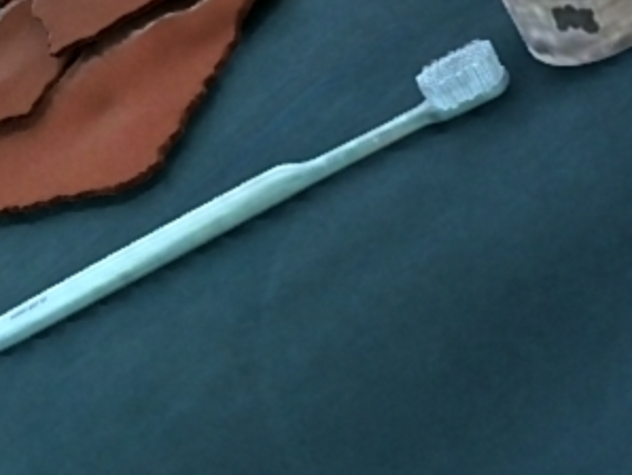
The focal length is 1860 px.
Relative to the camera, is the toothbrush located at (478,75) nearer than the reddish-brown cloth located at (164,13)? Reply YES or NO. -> YES
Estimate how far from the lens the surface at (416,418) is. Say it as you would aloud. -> Four hundred fifty-two millimetres
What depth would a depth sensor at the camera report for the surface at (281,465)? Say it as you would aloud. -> Four hundred sixty-three millimetres
